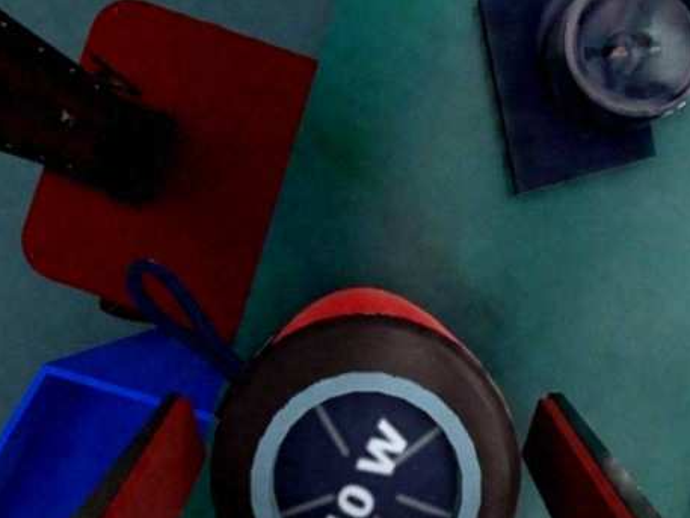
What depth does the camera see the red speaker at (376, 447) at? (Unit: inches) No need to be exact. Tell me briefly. The camera is separated from the red speaker at (376, 447) by 3 inches.
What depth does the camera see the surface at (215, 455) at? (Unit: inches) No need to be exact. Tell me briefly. The camera is separated from the surface at (215, 455) by 3 inches.
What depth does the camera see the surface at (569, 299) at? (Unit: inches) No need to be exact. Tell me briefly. The camera is separated from the surface at (569, 299) by 6 inches.
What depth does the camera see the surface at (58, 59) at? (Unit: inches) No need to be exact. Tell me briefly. The camera is separated from the surface at (58, 59) by 17 inches.
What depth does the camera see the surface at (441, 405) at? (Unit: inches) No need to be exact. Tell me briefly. The camera is separated from the surface at (441, 405) by 3 inches.
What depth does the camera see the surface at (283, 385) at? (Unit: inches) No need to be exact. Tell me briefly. The camera is separated from the surface at (283, 385) by 3 inches.
